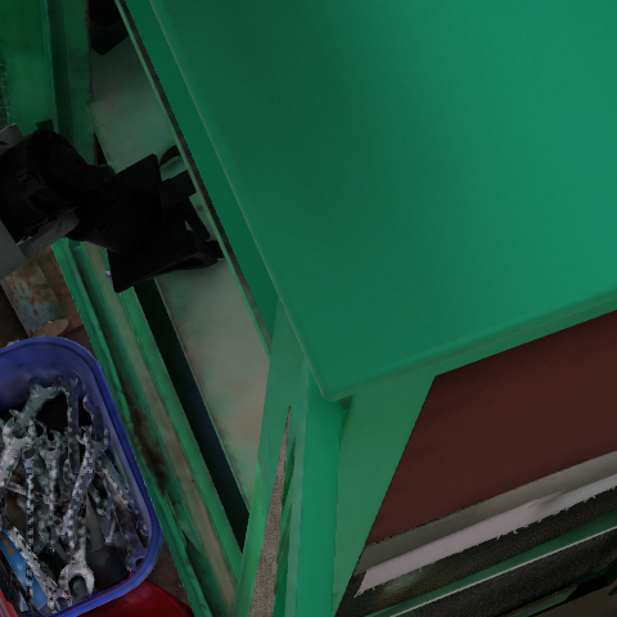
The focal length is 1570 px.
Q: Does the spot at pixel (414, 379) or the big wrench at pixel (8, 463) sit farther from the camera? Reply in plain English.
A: Of the spot at pixel (414, 379) and the big wrench at pixel (8, 463), the more remote from the camera is the big wrench at pixel (8, 463).
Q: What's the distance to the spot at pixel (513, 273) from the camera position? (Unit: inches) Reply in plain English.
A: Seen from the camera, the spot at pixel (513, 273) lies at a depth of 26.5 in.
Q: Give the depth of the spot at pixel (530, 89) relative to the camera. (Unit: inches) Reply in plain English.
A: The estimated depth of the spot at pixel (530, 89) from the camera is 28.0 in.
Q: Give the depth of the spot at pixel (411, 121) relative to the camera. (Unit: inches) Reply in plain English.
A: From where the picture was taken, the spot at pixel (411, 121) is about 27.5 in away.
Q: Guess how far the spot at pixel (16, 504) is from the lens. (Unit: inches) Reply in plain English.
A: The camera sees the spot at pixel (16, 504) at a depth of 67.8 in.
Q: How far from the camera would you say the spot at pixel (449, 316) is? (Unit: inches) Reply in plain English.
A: The spot at pixel (449, 316) lies at roughly 26.1 in from the camera.
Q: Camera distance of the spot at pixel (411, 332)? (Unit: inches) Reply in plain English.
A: The camera's distance to the spot at pixel (411, 332) comes out to 25.9 in.
